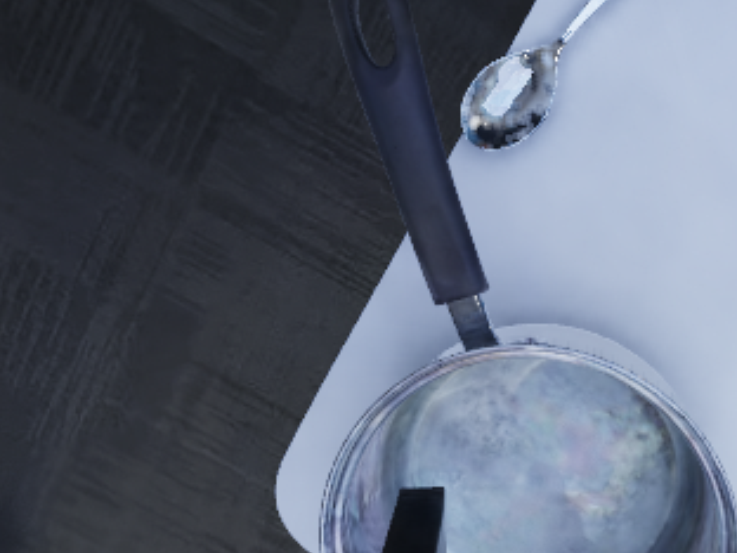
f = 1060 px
Find the depth of the silver spoon at (518, 102).
Answer: 49 centimeters.
For this image, determine the depth of the spot at pixel (29, 313).
Answer: Roughly 126 centimeters from the viewpoint.
As seen in the photo, which lies farther from the camera: the spot at pixel (634, 343) or the spot at pixel (239, 190)?
Answer: the spot at pixel (239, 190)
